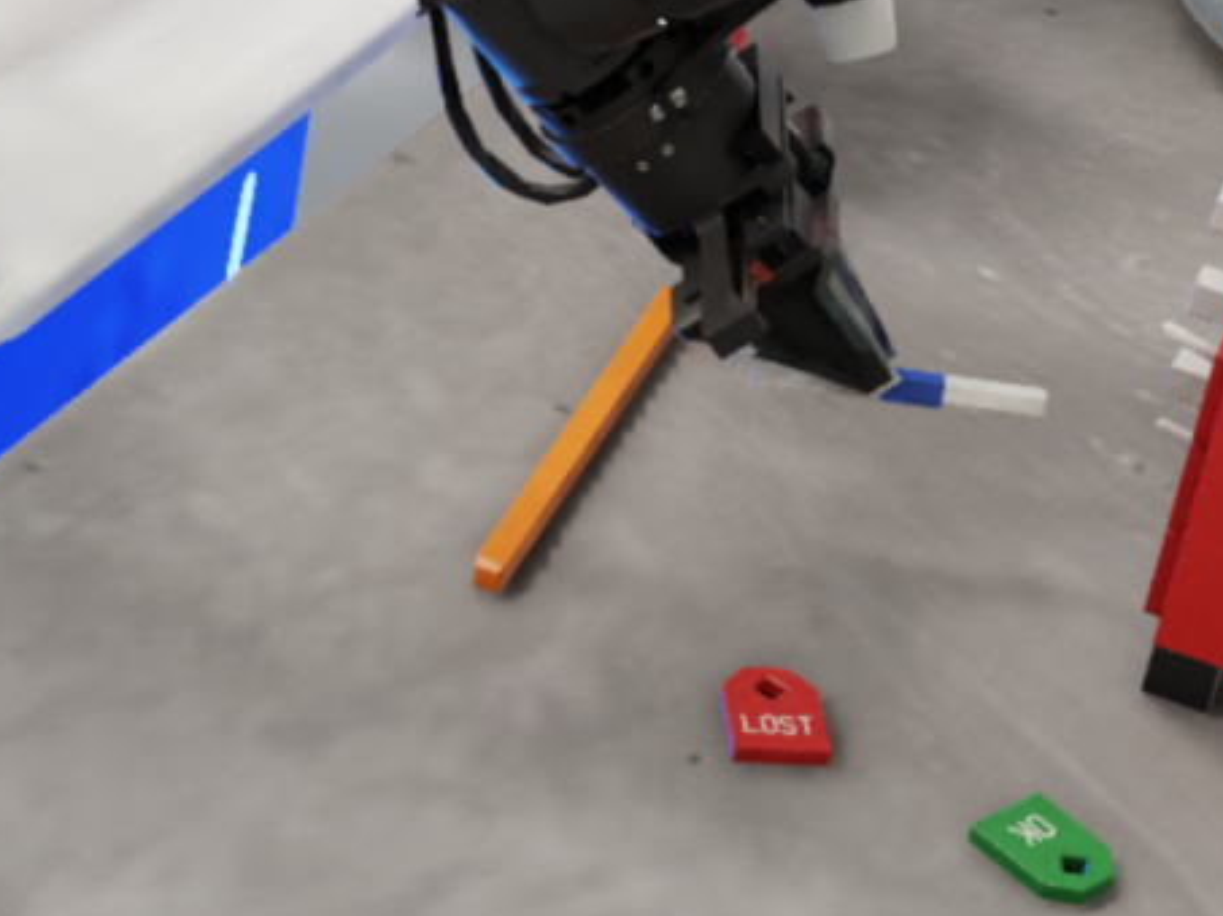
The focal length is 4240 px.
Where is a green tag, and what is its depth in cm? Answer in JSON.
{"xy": [1035, 836], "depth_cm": 127.3}
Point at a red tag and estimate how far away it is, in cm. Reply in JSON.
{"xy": [778, 722], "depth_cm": 129.4}
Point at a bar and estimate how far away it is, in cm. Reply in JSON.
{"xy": [535, 493], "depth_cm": 136.2}
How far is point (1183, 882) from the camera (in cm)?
127.9
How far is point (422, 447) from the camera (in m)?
1.389
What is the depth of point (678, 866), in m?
1.239
